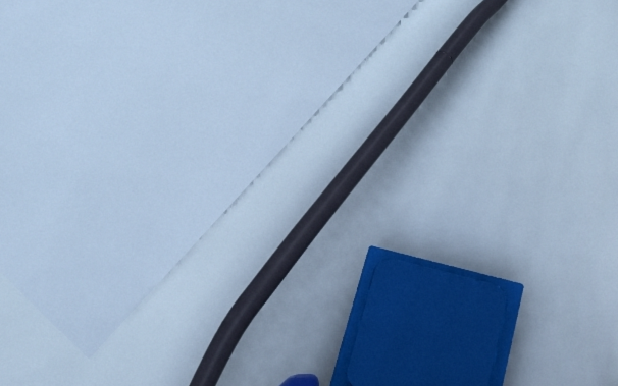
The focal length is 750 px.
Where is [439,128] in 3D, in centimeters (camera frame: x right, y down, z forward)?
(3.2, -1.6, 18.2)

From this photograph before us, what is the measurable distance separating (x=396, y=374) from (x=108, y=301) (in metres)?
0.073

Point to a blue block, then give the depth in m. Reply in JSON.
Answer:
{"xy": [419, 367], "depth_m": 0.140}

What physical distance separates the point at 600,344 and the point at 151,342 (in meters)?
0.099

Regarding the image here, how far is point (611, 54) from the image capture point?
18.3cm

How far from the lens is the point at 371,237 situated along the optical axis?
174 mm

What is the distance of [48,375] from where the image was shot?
173 millimetres

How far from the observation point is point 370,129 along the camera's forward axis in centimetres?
18.4

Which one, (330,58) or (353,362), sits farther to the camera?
(330,58)

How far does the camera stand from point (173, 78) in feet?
0.640

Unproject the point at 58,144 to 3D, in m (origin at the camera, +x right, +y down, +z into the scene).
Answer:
(-0.063, -0.012, 0.193)

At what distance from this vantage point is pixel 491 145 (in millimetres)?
179

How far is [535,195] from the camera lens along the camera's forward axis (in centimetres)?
17.3

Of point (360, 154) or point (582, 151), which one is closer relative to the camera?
point (360, 154)

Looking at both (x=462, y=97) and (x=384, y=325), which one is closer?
(x=384, y=325)

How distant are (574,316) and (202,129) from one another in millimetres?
98

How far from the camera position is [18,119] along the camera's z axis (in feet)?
0.645

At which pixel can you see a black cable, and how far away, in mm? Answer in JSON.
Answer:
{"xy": [255, 302], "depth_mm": 138}

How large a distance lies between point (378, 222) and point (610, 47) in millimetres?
72
